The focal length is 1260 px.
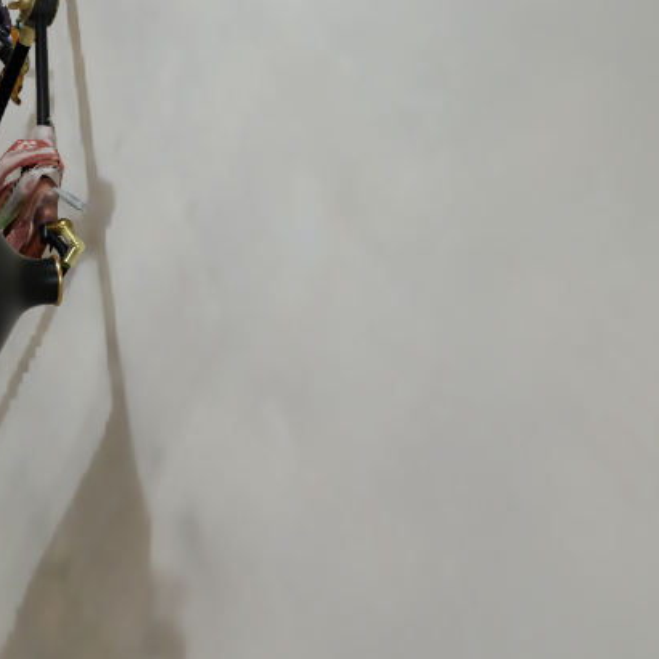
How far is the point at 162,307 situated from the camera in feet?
5.32

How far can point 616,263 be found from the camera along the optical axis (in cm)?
113.8

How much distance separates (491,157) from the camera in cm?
124.0

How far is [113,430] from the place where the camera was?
5.557 ft

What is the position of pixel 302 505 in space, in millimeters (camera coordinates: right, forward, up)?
(-31, 1429, -190)

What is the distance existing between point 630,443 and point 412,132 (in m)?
0.40

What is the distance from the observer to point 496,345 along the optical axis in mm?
1236

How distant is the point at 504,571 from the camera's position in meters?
1.23

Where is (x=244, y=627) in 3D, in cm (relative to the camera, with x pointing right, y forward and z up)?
(-9.8, 149.5, -33.3)

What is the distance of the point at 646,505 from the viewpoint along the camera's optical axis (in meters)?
1.12

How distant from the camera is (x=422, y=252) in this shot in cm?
130.4

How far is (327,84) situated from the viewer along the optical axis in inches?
55.44

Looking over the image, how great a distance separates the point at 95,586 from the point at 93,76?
2.274ft

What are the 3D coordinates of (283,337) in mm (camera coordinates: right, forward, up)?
(-54, 1456, -7)
